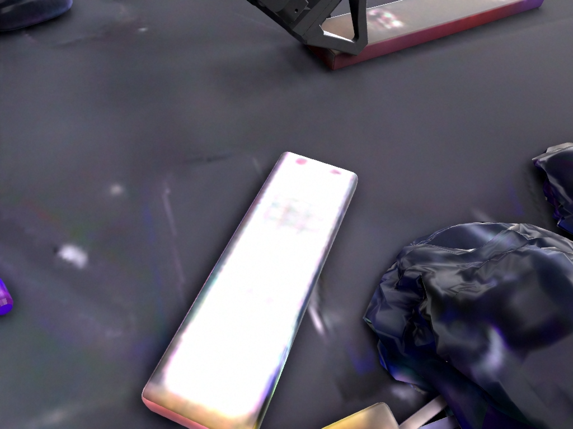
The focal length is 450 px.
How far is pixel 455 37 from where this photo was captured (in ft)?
1.383

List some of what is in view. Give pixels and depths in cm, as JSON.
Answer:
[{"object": "white remote control", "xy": [240, 362], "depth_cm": 20.7}]

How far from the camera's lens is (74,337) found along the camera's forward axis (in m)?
0.231

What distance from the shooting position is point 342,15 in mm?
404

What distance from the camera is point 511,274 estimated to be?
24.5 cm

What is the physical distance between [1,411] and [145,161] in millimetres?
166

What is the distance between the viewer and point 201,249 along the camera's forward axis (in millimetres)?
267

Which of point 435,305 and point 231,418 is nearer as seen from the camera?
point 231,418

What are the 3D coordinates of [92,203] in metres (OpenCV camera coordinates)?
(-0.123, -0.007, 0.284)

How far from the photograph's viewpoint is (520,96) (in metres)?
0.371

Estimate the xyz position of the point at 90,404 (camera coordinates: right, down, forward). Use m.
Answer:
(-0.092, 0.090, 0.212)

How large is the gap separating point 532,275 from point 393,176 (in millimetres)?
108

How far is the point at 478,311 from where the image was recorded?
22.9 centimetres

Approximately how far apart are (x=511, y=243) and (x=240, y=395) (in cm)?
17.6

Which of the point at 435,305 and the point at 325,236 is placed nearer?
the point at 435,305

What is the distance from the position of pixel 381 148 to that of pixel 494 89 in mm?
129

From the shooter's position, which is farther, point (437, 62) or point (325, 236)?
point (437, 62)

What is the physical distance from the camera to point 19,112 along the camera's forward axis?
332mm
